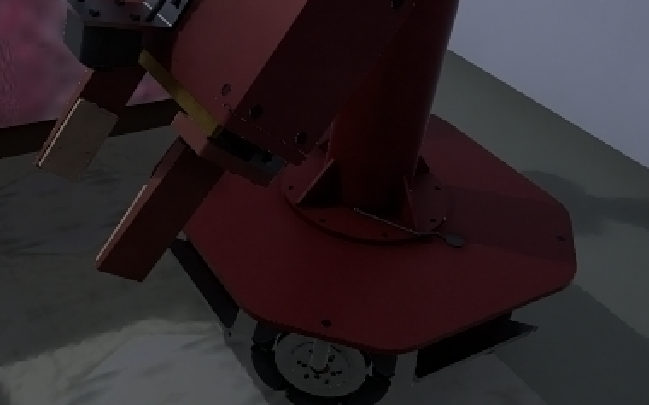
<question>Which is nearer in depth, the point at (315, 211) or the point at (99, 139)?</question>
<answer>point at (99, 139)</answer>
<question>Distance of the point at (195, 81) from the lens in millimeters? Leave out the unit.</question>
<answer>264</answer>
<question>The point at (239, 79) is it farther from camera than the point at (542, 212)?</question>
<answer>No.</answer>
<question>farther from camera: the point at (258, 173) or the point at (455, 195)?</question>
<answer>point at (455, 195)</answer>
